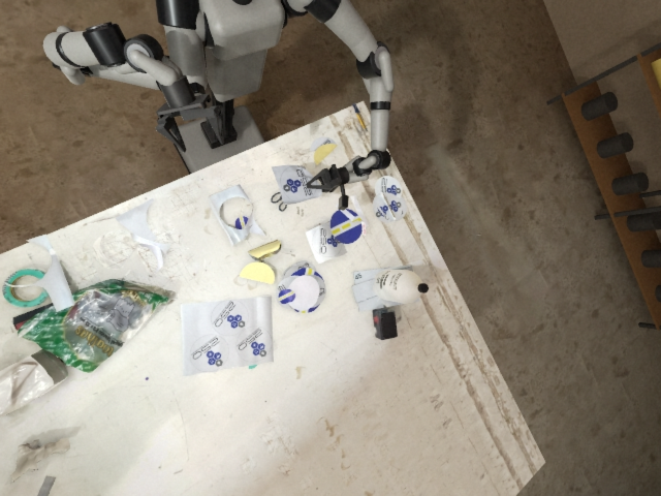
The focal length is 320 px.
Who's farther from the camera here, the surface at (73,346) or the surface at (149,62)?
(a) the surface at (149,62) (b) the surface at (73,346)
b
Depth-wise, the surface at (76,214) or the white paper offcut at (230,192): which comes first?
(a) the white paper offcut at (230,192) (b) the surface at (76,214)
a
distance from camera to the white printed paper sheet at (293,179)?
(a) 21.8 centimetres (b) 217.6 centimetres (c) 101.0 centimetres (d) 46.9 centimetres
c
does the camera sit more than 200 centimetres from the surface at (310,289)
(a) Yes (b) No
b
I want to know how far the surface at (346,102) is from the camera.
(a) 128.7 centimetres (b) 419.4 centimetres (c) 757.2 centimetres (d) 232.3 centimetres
d
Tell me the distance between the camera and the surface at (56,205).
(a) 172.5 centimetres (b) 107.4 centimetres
a
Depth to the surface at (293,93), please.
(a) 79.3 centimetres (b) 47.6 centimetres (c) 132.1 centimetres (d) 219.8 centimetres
d
